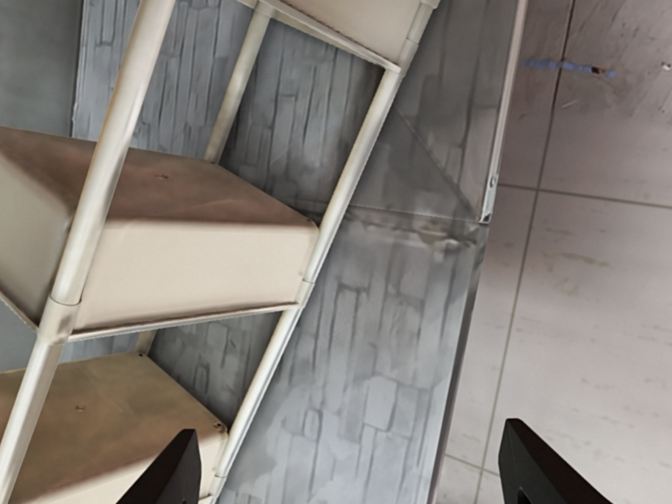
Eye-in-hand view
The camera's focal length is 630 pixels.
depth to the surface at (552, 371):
92.5 cm.
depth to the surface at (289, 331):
58.1 cm.
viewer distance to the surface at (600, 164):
89.1 cm.
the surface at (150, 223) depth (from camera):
38.9 cm.
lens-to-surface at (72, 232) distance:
34.4 cm.
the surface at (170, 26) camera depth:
67.7 cm.
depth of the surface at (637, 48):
86.6 cm.
